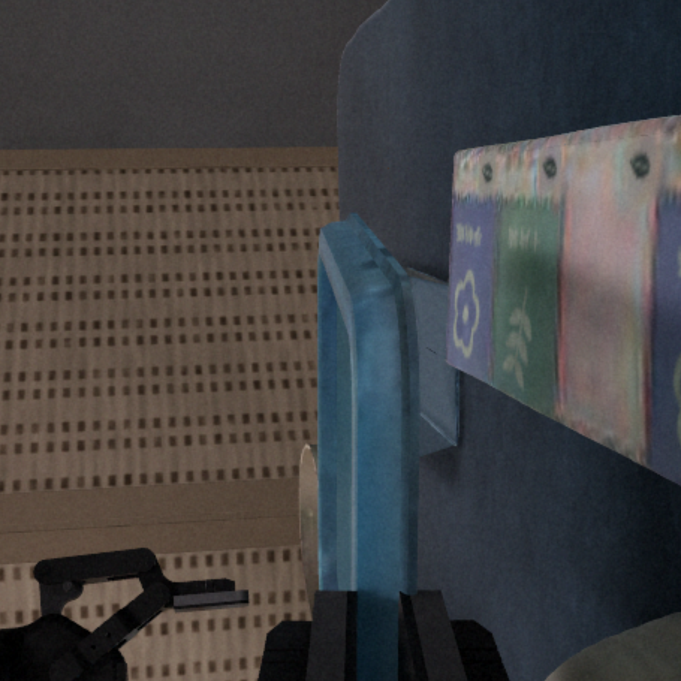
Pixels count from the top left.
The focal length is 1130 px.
Estimate the camera's range to the point at (385, 675). Use cm. No need to be exact. Return JSON. Answer: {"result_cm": 18}
Given 67 centimeters, is the point at (585, 147) nearer the camera than that? Return JSON. Answer: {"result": true}
Depth estimate for the point at (617, 135), please. Use cm. No need to be exact. Return JSON. Answer: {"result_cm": 25}
need distance the point at (181, 565) to the point at (259, 346)
Use cm. No need to be exact. Return JSON. Answer: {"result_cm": 25}
